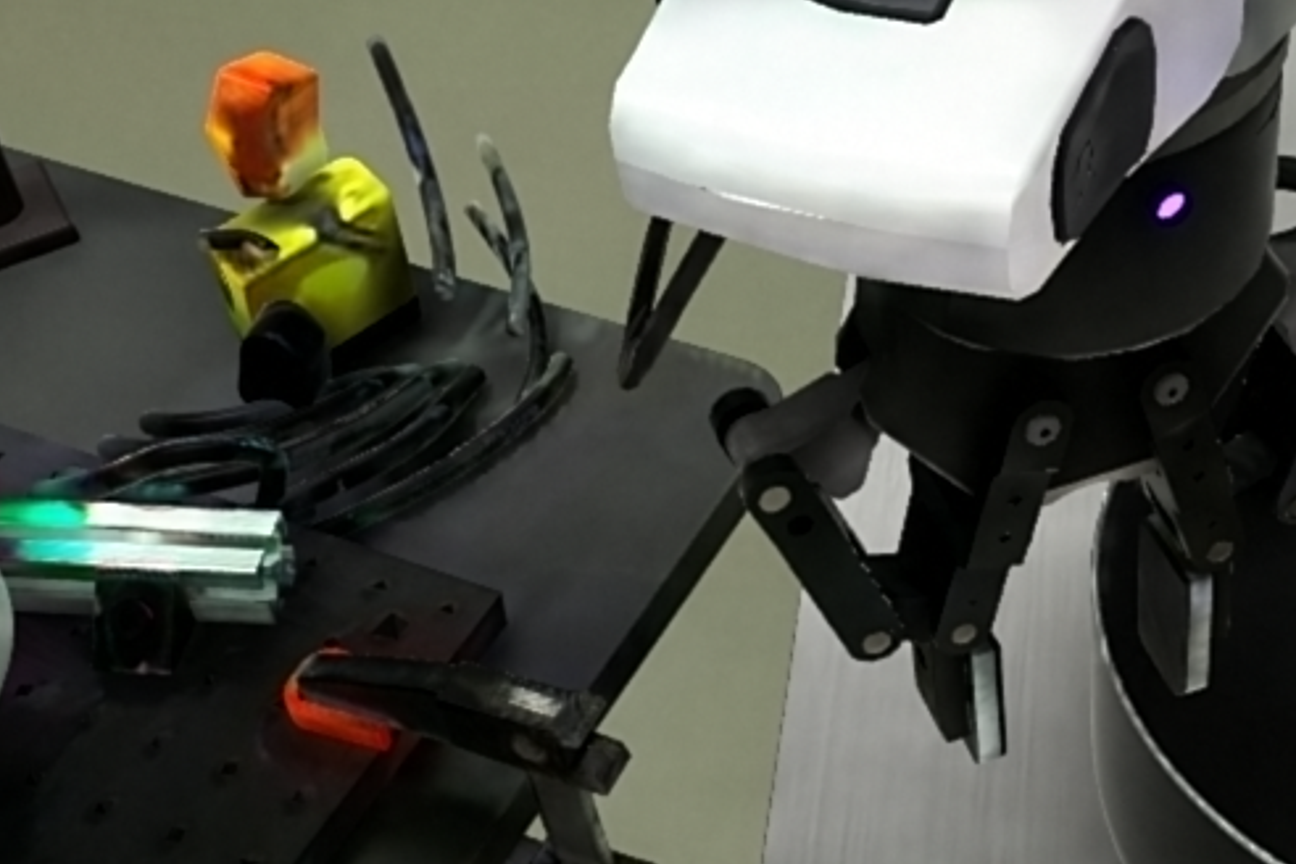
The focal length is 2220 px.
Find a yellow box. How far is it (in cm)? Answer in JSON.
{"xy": [330, 262], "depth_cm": 75.6}
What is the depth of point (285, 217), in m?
0.76
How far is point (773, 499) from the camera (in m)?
0.39
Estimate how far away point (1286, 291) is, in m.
0.41
